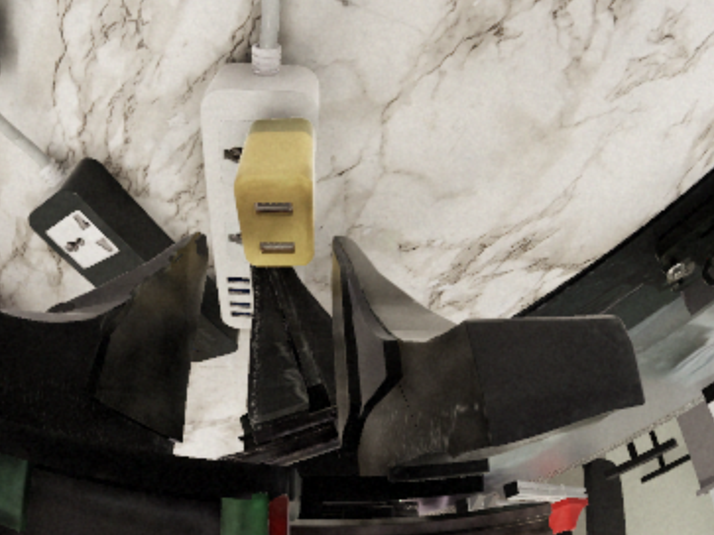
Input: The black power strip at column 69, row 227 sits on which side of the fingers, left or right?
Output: left
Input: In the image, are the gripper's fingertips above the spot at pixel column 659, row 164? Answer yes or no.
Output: no
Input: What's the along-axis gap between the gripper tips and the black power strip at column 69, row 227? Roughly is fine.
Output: 4 cm
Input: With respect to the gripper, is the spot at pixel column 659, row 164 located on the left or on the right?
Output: right
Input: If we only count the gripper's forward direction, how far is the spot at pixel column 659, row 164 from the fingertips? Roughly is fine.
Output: 8 cm
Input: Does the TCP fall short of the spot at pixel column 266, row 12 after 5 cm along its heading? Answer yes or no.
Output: yes
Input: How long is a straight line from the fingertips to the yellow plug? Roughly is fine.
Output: 2 cm
